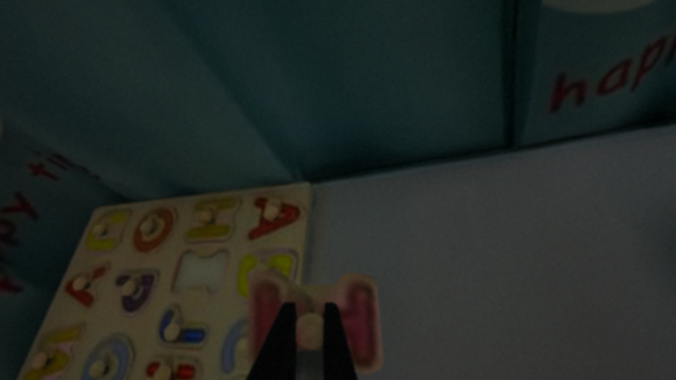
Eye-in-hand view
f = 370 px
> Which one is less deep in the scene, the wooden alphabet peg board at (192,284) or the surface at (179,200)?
the wooden alphabet peg board at (192,284)
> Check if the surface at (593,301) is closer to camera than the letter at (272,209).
yes
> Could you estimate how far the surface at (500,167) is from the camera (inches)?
8.7 in
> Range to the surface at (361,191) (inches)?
9.7 in
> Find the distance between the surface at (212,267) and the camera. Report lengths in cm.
25.6 cm
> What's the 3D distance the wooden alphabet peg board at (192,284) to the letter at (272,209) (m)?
0.075 m
